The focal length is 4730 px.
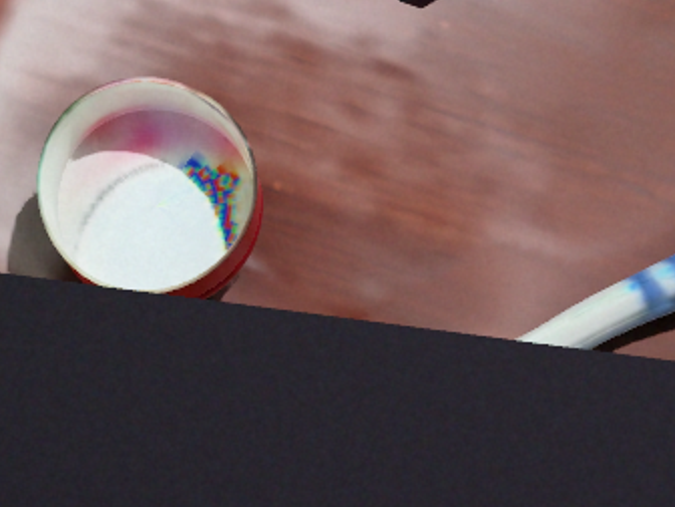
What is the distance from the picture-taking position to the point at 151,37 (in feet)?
2.19

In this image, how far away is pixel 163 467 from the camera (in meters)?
0.25

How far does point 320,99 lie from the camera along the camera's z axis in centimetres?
66.5

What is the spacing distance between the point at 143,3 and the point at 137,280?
4.0cm

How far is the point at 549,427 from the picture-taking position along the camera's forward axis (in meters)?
0.25

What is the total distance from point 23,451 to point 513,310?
1.352 feet

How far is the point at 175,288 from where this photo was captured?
64.3cm

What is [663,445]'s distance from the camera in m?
0.25

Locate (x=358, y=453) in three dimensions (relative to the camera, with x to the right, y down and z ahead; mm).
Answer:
(1, 10, 248)

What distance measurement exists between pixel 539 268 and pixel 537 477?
0.41 metres

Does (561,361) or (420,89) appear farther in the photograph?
(420,89)

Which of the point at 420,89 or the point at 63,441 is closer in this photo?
the point at 63,441

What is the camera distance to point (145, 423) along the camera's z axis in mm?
249

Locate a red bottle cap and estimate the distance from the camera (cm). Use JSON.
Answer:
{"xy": [163, 182], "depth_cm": 66.2}

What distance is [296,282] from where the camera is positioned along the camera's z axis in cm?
66.1

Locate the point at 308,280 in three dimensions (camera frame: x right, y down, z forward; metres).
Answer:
(-0.004, 0.004, 0.661)
